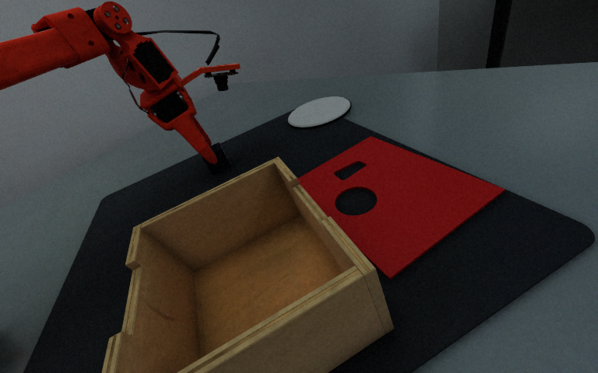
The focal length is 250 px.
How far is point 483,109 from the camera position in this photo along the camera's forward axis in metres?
0.295

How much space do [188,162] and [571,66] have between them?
0.546 meters

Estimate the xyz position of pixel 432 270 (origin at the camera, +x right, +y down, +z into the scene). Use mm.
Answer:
(88, 55, 164)

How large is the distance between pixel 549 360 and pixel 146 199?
16.40 inches

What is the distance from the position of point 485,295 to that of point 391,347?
63 mm

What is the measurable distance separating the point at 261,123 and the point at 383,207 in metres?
0.321

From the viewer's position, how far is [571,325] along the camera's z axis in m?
0.126

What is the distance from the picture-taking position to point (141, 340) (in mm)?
122

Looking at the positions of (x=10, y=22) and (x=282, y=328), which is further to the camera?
(x=10, y=22)

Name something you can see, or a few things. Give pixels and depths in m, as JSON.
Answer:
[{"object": "dark grey mat", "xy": [479, 256], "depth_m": 0.163}, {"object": "wooden box", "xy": [269, 300], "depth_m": 0.176}, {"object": "red flat plate", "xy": [401, 224], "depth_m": 0.195}]

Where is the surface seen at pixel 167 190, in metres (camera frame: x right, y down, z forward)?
(-0.188, 0.006, 0.358)

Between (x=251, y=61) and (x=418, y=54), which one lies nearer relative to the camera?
(x=251, y=61)

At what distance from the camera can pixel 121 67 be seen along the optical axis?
255mm

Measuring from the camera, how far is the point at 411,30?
162.0 cm

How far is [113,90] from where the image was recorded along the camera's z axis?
613 mm

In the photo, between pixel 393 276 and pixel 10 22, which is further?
pixel 10 22

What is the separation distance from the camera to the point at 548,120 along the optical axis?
0.248m

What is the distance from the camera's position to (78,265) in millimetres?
281
